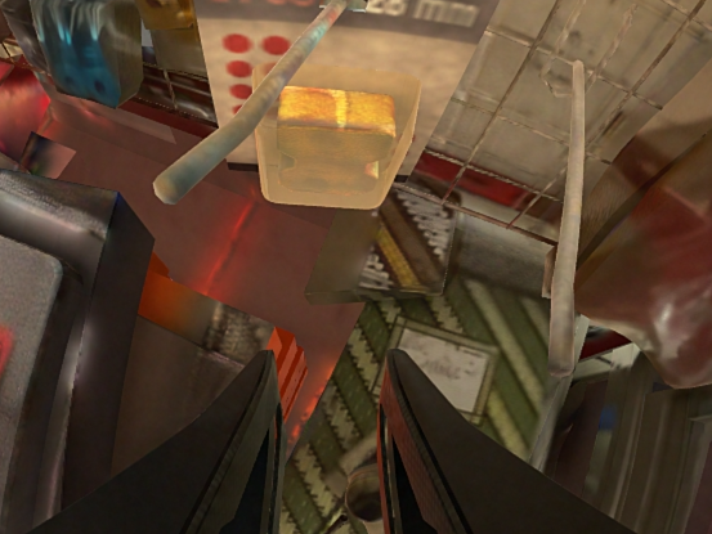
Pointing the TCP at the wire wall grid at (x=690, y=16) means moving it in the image up.
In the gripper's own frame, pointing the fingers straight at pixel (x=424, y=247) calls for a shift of 7.7 centimeters right and 9.9 centimeters down.
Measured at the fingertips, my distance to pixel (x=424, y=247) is 26.7 centimeters.
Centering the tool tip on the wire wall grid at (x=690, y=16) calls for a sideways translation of 13.2 centimeters right.
